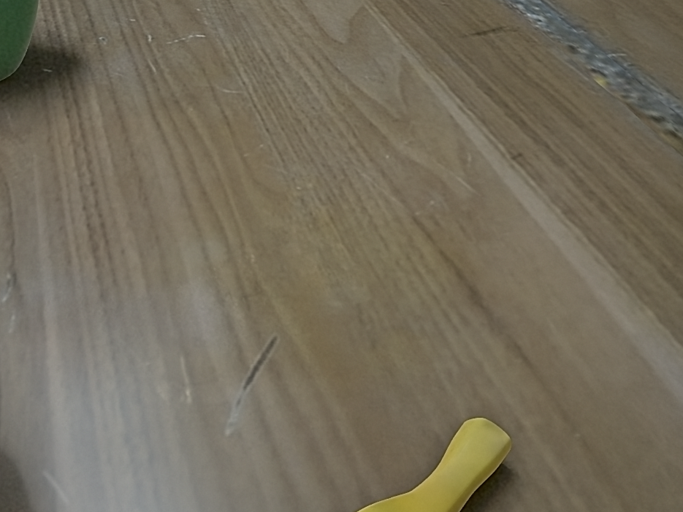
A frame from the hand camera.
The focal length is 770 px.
Point x=250, y=399 sits 22.9 centimeters from the camera.
Point x=98, y=364 sits 24.1 centimeters from the camera.
Point x=177, y=478 sits 21.1 centimeters from the camera.
Point x=500, y=399 sits 22.4 centimeters from the camera.
Point x=421, y=130 sits 32.5 centimeters from the camera.
Point x=620, y=245 sits 26.8 centimeters from the camera.
The estimated distance from point x=250, y=399 to point x=421, y=130 is 14.8 centimeters.
